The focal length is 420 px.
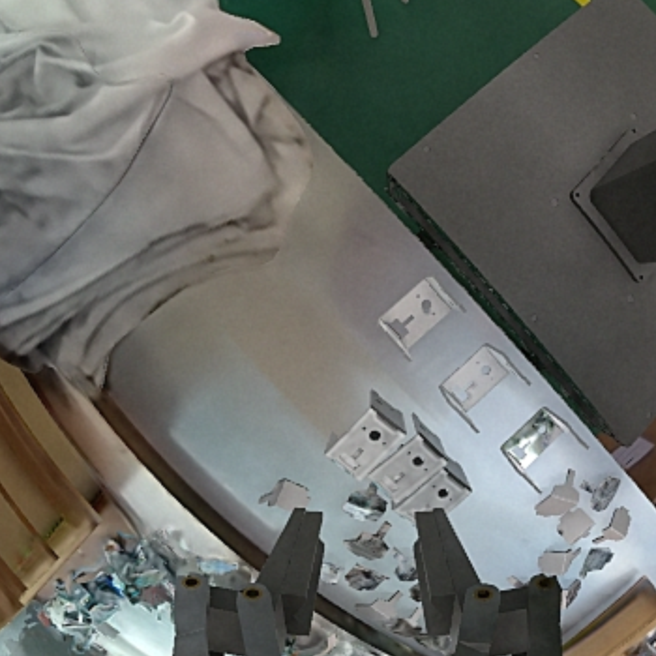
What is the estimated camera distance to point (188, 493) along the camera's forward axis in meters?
0.229

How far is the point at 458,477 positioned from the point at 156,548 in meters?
0.177

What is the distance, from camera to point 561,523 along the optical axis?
212 millimetres

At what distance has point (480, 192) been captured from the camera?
1.643ft

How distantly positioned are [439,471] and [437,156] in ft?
1.449

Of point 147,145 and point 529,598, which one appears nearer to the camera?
point 529,598

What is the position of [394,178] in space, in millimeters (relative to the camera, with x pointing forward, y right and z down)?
(517, 87, -195)

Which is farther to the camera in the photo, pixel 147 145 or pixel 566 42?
pixel 566 42

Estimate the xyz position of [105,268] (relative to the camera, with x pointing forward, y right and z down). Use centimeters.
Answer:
(19.4, -11.6, -2.5)

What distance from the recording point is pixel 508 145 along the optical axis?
1.601ft

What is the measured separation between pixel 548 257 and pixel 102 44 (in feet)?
1.784

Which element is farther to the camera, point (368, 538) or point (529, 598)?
point (368, 538)

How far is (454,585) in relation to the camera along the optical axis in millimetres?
114

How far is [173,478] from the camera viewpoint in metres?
0.229

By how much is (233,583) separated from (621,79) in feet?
2.531

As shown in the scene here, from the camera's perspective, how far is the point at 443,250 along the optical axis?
2.012 ft

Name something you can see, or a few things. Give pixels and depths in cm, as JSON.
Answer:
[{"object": "shallow rectangular tray", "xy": [640, 600], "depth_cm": 19.1}]

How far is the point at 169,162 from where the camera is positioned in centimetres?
18.5
